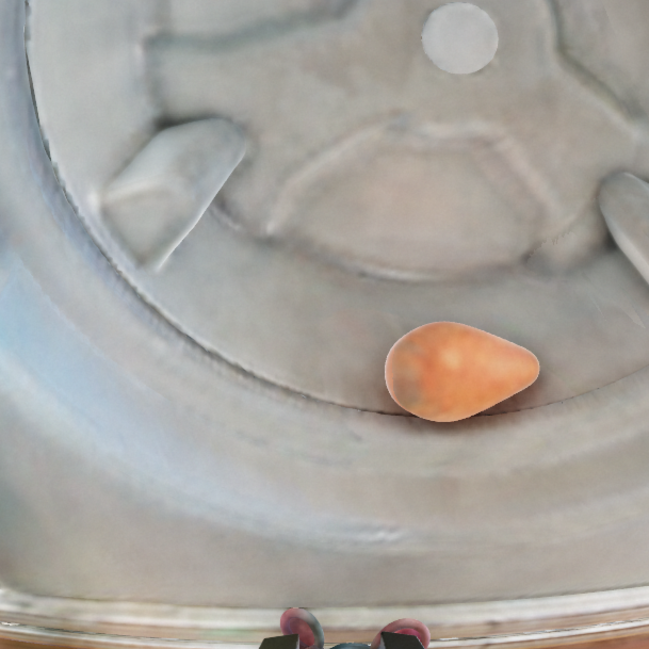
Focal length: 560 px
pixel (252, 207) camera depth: 207 millimetres.
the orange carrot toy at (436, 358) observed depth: 160 millimetres.
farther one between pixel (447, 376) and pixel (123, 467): Pixel (447, 376).
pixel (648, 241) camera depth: 170 millimetres.
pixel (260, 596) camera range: 178 millimetres.
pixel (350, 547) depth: 160 millimetres.
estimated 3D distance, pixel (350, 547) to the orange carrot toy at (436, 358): 63 millimetres.
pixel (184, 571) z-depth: 168 millimetres.
